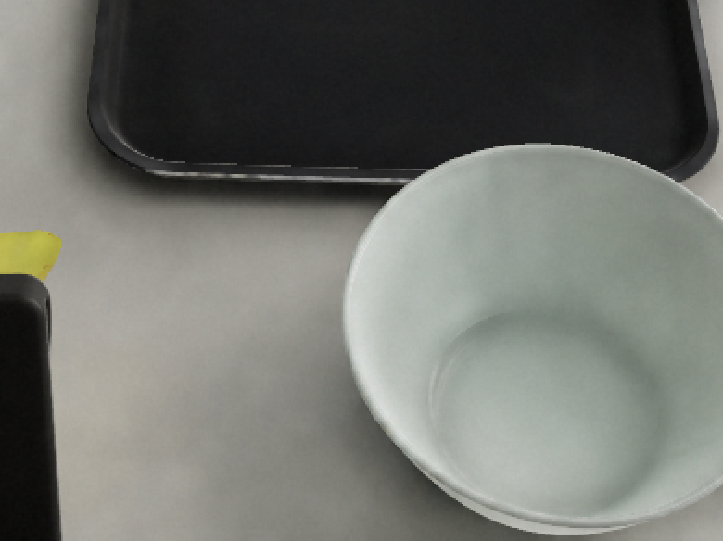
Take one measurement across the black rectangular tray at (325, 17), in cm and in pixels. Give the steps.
True span: about 20.7 cm
Opposite edges: (98, 6), (702, 24)
Span in the image = sqrt((702 - 98)^2 + (24 - 6)^2) = 604 px
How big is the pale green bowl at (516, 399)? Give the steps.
True span: about 11.8 cm
Opposite edges: (409, 181), (717, 489)
Span in the image = sqrt((717 - 409)^2 + (489 - 181)^2) = 436 px
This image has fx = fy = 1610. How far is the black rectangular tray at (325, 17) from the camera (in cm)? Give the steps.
Distance = focal length * true span / span in the image = 1610 * 20.7 / 604 = 55.2 cm
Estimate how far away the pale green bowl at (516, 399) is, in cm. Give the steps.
Distance = focal length * true span / span in the image = 1610 * 11.8 / 436 = 43.6 cm
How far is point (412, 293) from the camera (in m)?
0.457
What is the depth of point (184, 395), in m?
0.466
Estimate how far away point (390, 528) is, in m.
0.445
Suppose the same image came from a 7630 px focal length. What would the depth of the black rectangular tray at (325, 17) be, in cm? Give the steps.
Distance = focal length * true span / span in the image = 7630 * 20.7 / 604 = 261.5 cm
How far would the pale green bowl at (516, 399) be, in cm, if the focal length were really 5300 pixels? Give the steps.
Distance = focal length * true span / span in the image = 5300 * 11.8 / 436 = 143.4 cm
